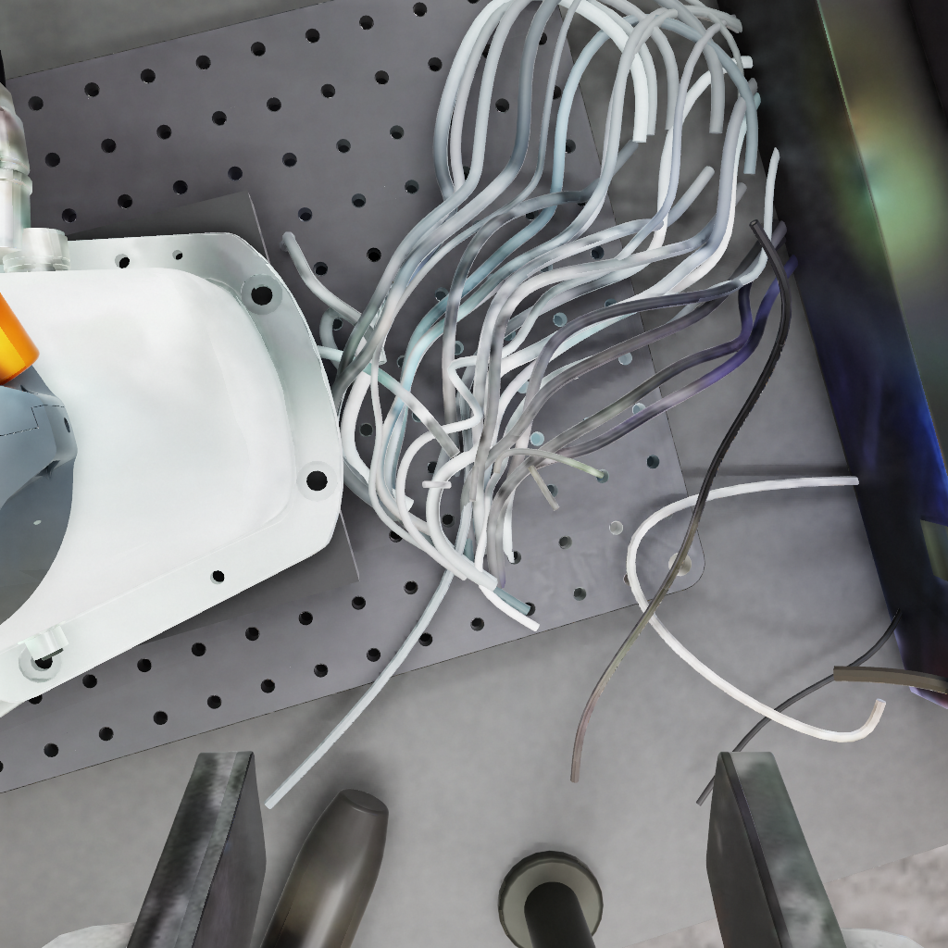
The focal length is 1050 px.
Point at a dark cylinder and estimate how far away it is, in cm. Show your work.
Pixel: (345, 880)
Endpoints: (294, 862), (372, 894)
Apparent size = √((372 - 294)² + (894 - 862)²) = 84 px
Real size ≈ 3.8 cm
Distance = focal length × real size / apparent size = 1050 × 3.8 / 84 = 47.5 cm
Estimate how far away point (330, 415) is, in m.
0.436
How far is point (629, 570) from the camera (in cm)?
47.9
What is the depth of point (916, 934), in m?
1.516
